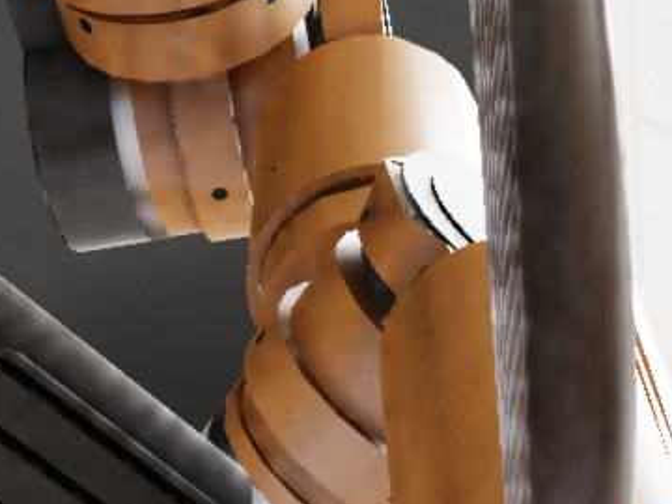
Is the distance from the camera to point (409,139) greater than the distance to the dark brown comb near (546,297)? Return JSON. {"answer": true}
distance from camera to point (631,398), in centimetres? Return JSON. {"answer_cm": 8.0}
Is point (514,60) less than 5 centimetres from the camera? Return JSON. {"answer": false}
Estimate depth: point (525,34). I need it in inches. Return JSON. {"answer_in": 3.3}
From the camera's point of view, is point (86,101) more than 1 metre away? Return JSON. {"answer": false}
